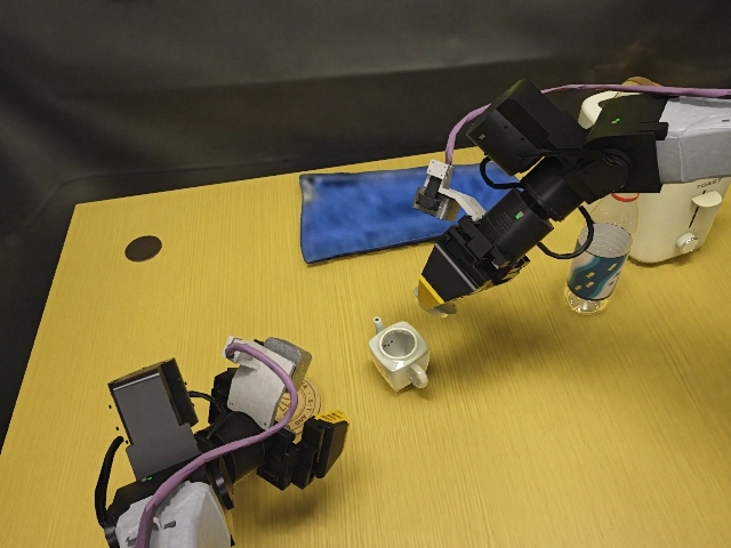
Input: Distance between pixel (32, 459) and the white square teapot at (401, 353) please
A) 0.478 metres B) 0.910 metres
Output: A)
Input: Depth-wise, how much farther is pixel (25, 148) than the white square teapot at (401, 353)?
A) 0.593 metres B) 0.279 metres
Output: B)
Input: Determine whether pixel (226, 88) is positioned at a distance of less than 2 metres from the camera.
A) Yes B) No
Output: A)
Input: From pixel (289, 131), how far is pixel (611, 16)?
A) 0.554 metres B) 1.051 metres
Output: A)
Input: Depth of pixel (289, 131) from the viewer?
A) 0.620 metres B) 1.118 metres
Output: B)
